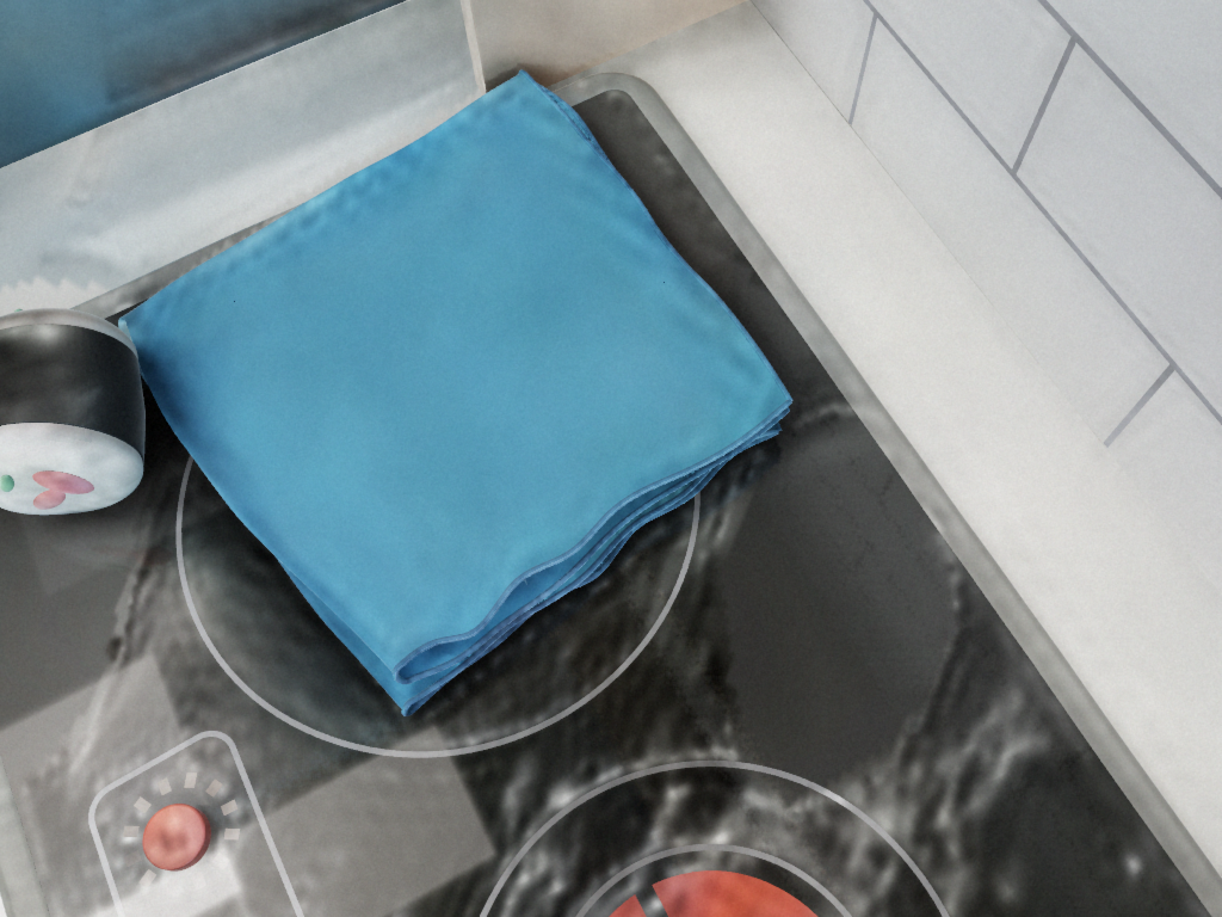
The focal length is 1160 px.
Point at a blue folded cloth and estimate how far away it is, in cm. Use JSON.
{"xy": [362, 392], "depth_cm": 24.0}
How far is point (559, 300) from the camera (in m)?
0.248
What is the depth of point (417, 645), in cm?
21.3
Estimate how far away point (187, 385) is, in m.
0.245
